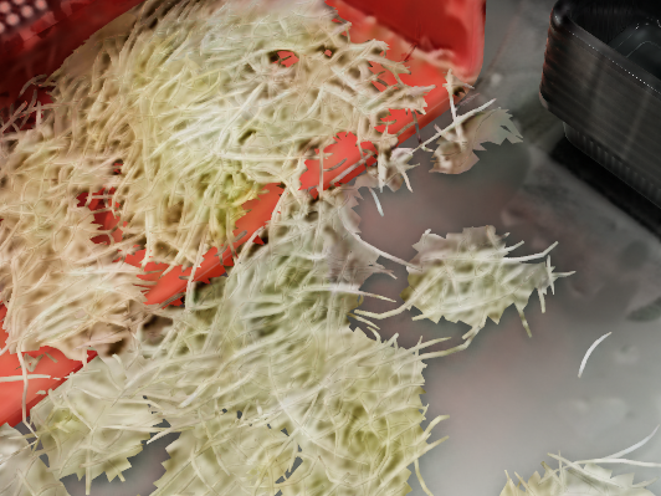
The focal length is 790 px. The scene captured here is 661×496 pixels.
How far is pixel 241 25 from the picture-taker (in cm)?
65.3

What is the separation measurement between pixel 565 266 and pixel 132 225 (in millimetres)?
315

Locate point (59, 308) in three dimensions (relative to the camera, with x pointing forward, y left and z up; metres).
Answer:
(0.551, 0.187, -0.042)

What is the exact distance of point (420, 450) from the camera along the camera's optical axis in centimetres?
48.7

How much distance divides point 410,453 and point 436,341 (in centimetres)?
7.7

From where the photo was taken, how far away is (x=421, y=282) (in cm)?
55.7

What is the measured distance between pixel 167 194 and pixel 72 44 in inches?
8.11

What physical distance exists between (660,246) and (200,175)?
0.341 metres

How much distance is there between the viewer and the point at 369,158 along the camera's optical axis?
24.10 inches

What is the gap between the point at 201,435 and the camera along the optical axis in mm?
513

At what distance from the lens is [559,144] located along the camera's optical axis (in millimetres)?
612

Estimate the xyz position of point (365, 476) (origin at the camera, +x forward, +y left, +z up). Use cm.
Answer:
(48.8, -2.2, -14.2)

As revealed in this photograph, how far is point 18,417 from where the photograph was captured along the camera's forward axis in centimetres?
53.5

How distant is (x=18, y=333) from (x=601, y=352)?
397 mm

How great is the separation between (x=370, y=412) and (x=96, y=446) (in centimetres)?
17.7

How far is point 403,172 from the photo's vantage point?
1.948ft

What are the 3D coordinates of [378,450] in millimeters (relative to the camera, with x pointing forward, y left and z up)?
(491, -30, -126)

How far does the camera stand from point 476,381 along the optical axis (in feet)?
1.712
